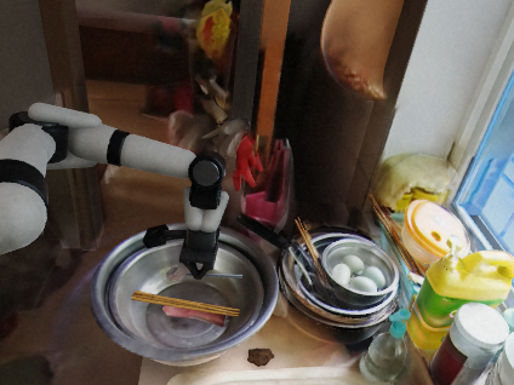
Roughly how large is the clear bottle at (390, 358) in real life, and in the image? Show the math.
Physical size ≈ 7.2 cm
Opposite edges: (368, 349), (403, 364)
Size in pixels = √((403 - 368)² + (364 - 349)²) = 38 px
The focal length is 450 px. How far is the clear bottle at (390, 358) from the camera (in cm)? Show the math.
Depth = focal length × physical size / size in pixels = 450 × 7.2 / 38 = 85.3 cm
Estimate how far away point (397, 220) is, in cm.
112.3
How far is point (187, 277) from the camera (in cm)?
101.7
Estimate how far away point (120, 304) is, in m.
0.87
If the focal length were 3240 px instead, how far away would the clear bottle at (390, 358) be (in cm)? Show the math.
Depth = focal length × physical size / size in pixels = 3240 × 7.2 / 38 = 613.9 cm
